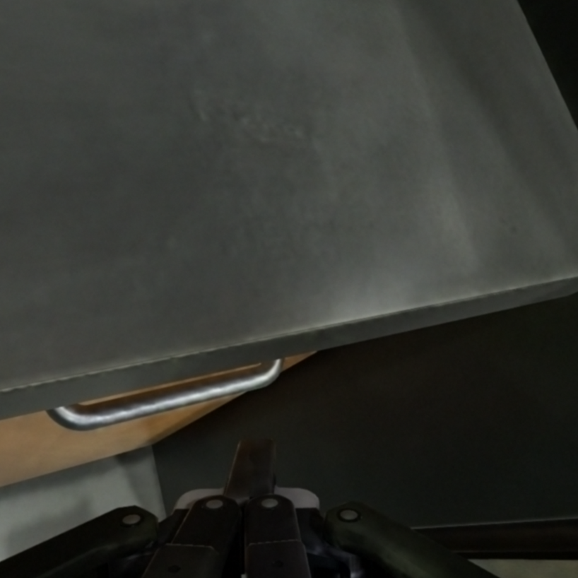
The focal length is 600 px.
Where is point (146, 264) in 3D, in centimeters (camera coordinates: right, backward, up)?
(-3.7, -15.5, 0.6)

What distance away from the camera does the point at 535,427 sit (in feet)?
1.04

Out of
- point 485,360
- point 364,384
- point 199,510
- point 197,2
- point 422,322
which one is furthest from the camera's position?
point 364,384

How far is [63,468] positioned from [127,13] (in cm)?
74.2

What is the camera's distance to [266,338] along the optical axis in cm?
16.3

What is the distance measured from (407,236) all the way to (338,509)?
0.10 metres

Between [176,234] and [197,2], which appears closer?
[176,234]

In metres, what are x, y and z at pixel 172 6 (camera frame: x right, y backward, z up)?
(-0.037, -0.191, 0.090)

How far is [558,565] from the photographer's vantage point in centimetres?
32.0

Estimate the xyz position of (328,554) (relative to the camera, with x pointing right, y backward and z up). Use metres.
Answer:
(0.009, -0.132, -0.058)

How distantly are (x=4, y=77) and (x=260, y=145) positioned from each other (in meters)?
0.07

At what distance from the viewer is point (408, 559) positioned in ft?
0.39

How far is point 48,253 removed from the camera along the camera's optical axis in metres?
0.14

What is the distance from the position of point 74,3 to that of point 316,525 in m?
0.16

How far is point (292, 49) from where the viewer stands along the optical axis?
209 mm

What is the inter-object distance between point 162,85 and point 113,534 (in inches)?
4.83

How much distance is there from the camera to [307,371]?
1.696 ft

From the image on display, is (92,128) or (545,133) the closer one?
(92,128)

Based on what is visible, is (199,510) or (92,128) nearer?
(199,510)

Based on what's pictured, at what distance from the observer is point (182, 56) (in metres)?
0.18

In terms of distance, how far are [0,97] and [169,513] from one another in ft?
2.79

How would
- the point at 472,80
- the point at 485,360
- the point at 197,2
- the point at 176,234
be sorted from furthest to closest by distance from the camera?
the point at 485,360, the point at 472,80, the point at 197,2, the point at 176,234

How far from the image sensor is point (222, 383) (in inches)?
9.92
